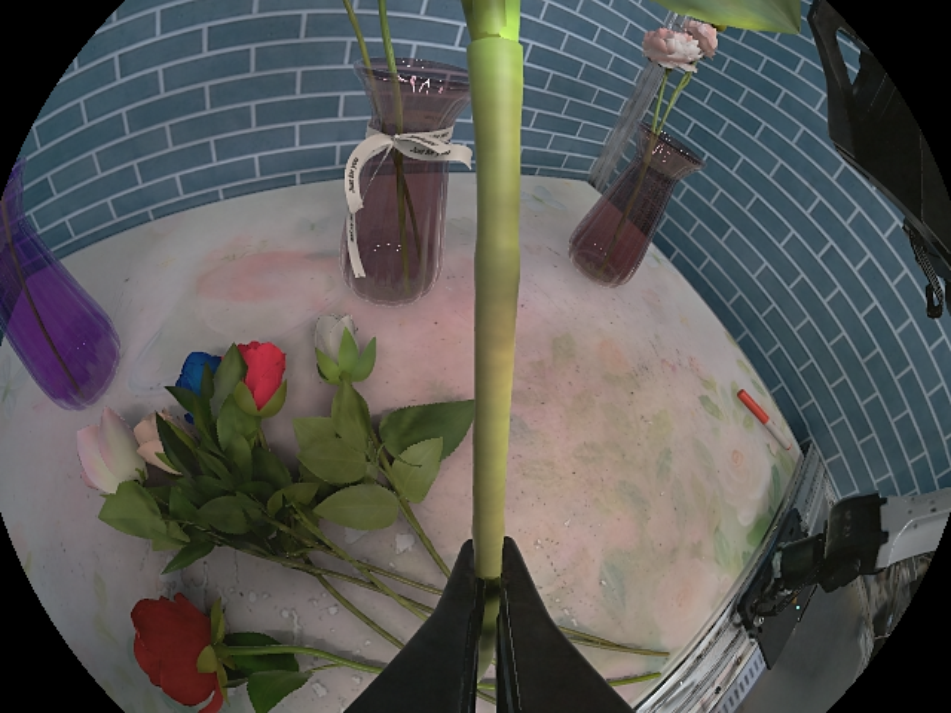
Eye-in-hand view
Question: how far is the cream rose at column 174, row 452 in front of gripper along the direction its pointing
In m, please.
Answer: 0.056 meters

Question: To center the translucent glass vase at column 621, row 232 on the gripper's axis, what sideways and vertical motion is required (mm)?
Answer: 164 millimeters right / 88 millimeters up

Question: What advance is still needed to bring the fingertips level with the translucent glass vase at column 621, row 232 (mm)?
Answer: 342 millimeters

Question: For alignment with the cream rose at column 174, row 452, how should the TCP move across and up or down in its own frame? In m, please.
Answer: 0.198 meters left / 0.028 meters down

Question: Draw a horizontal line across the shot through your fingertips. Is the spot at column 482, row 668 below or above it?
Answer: Below

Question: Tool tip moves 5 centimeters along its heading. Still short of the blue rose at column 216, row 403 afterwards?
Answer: Yes

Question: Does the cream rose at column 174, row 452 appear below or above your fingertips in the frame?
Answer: Above

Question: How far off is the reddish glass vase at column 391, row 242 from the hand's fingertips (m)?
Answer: 0.239 meters

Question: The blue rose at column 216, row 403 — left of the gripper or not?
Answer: Yes

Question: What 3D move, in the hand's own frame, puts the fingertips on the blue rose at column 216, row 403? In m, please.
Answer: 0.187 meters left / 0.015 meters down / 0.101 meters forward

